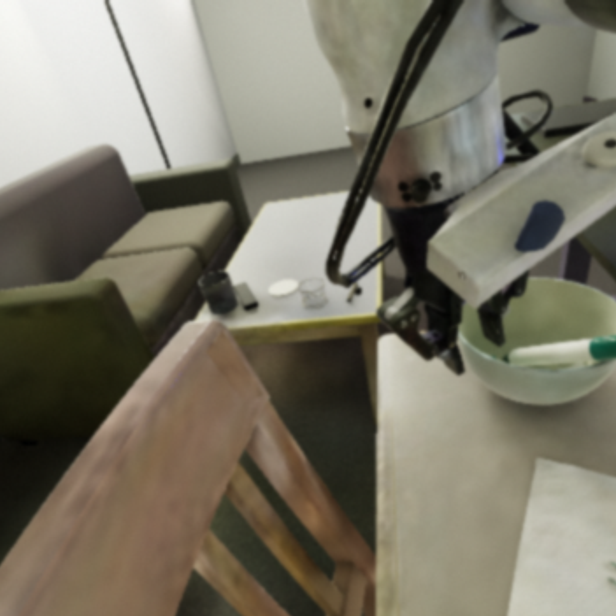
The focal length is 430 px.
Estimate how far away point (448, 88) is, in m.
0.212
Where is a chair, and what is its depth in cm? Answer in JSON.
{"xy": [195, 393], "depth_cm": 33.7}
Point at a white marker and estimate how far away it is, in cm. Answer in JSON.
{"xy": [536, 353], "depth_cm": 39.9}
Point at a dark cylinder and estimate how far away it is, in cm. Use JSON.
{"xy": [211, 283], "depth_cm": 131.5}
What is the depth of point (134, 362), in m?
1.338
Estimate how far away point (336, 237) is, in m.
0.222
